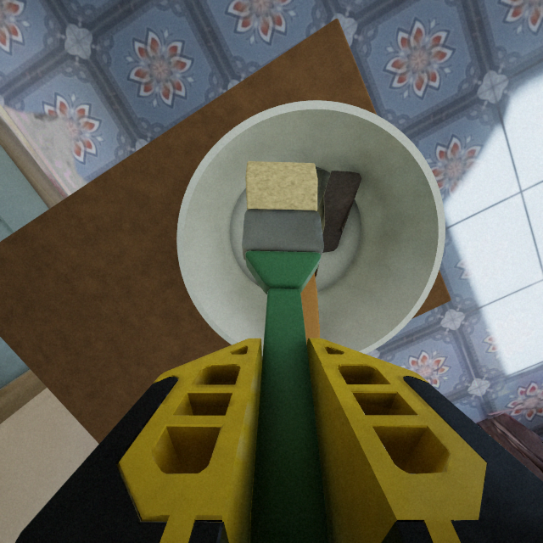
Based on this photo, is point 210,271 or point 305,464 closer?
point 305,464

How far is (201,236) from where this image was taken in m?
0.22

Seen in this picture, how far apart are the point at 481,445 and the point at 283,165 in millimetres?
152

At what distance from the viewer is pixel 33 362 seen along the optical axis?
36.0cm

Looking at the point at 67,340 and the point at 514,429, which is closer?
the point at 67,340

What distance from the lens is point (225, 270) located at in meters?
0.27

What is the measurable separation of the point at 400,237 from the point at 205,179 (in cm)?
17.8

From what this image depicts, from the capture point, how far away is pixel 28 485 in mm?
515

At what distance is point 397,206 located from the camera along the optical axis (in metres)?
0.22

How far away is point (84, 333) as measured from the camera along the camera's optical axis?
0.35 meters

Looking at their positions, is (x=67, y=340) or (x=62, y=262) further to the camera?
(x=67, y=340)

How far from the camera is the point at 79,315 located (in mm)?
341

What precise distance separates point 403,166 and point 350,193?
0.07 m

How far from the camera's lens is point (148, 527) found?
0.03m

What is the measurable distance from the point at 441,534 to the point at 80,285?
40.8 centimetres

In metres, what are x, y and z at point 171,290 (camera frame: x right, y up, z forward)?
(-0.134, -0.026, 0.331)

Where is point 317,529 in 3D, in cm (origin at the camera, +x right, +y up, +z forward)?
(1.2, -6.9, 6.6)
